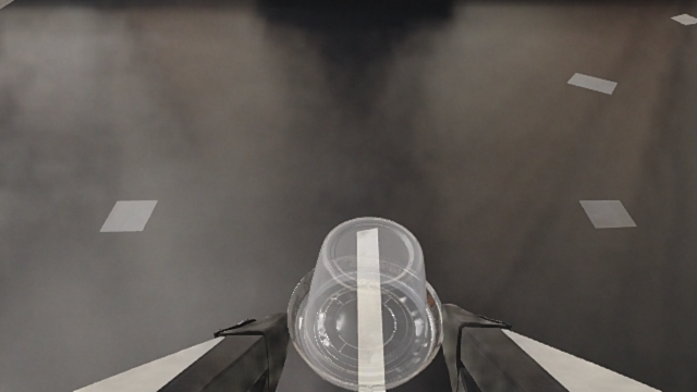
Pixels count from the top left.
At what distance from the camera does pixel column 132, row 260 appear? 21.1 cm
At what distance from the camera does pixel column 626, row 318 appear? 18.5 cm
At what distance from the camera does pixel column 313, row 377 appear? 16.8 cm
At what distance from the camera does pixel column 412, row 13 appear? 43.6 cm
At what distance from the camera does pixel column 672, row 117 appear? 29.6 cm
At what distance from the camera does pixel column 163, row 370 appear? 10.4 cm
